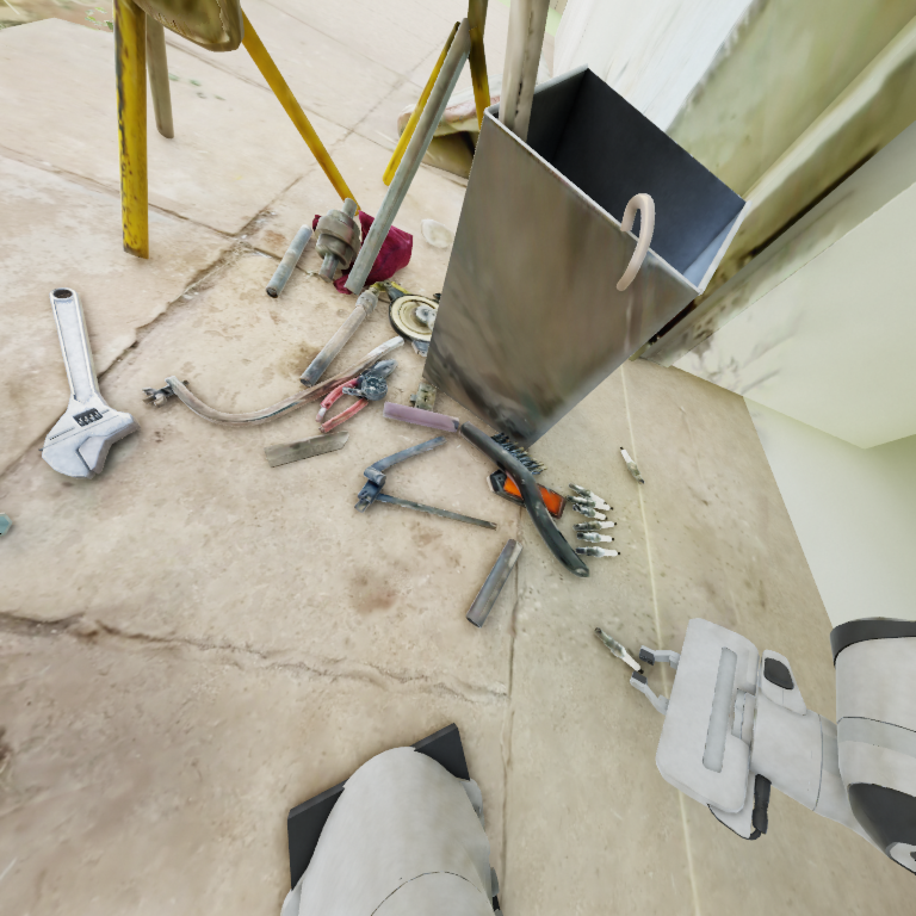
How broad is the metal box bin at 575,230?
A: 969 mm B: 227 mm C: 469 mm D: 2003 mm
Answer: B
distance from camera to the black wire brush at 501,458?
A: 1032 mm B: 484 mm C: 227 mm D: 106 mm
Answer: B
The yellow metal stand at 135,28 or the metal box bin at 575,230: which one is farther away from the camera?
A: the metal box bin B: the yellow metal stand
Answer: B
